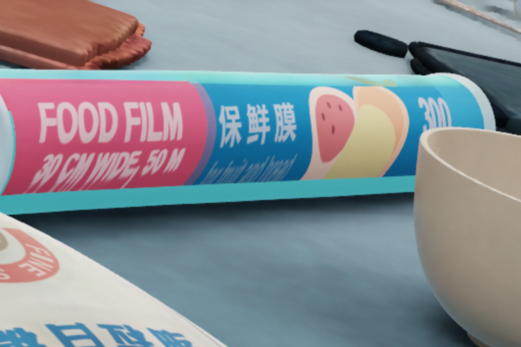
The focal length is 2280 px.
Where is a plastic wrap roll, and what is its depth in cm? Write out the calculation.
Position in the image: (307, 122)
Opposite edges: (198, 70), (198, 202)
Apparent size = 202 - 70 = 132 px
Physical size ≈ 4.8 cm
Depth = focal length × physical size / apparent size = 2280 × 4.8 / 132 = 82.9 cm
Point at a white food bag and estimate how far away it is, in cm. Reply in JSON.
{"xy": [6, 283], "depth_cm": 59.9}
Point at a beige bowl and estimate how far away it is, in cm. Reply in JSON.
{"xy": [498, 263], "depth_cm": 72.5}
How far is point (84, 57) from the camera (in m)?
0.98
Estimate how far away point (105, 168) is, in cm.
76.4
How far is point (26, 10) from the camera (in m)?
1.01
